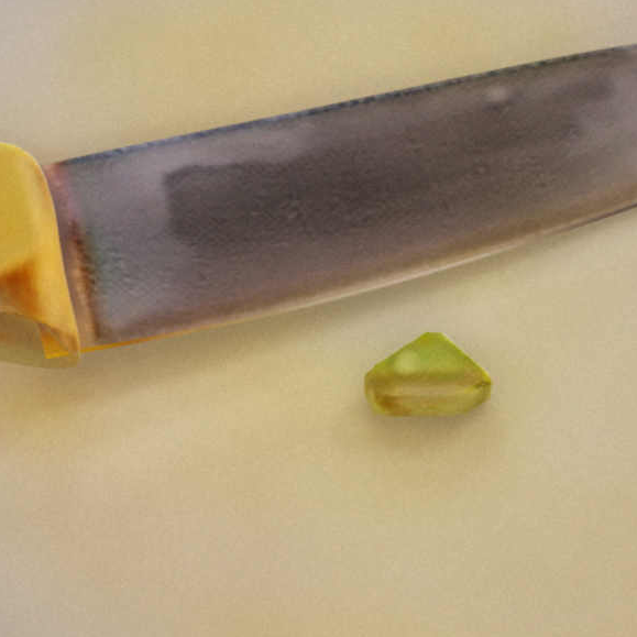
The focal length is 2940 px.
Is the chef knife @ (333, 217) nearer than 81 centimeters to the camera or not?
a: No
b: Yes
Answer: b
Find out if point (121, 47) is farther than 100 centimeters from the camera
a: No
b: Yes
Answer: a
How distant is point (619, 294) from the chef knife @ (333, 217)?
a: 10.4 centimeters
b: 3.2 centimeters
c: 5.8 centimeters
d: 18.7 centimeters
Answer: c
